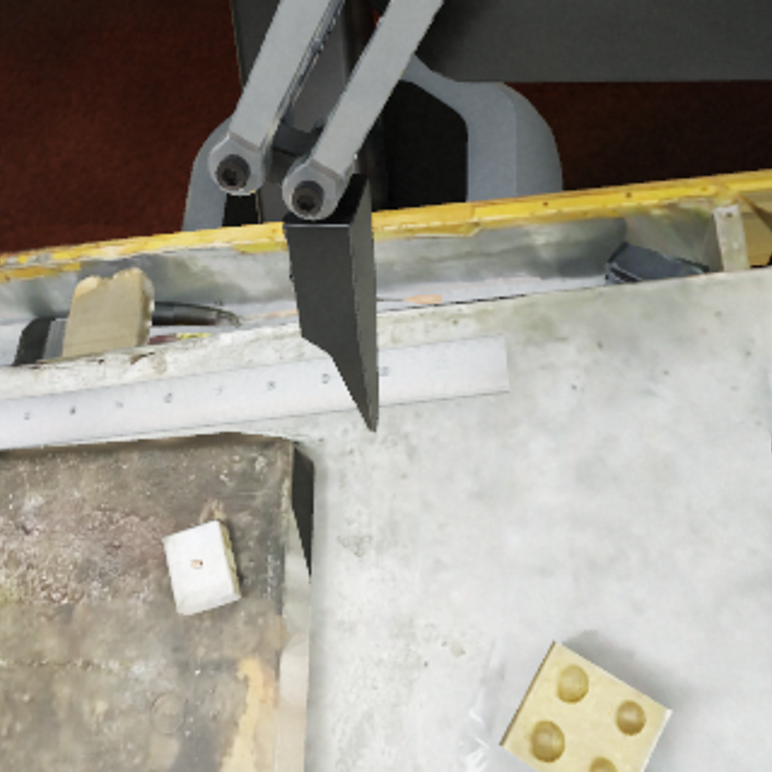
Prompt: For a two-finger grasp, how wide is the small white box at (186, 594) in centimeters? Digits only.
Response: 2.5

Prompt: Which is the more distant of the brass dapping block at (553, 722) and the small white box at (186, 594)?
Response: small white box

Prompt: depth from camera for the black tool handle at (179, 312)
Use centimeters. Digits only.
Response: 61.7

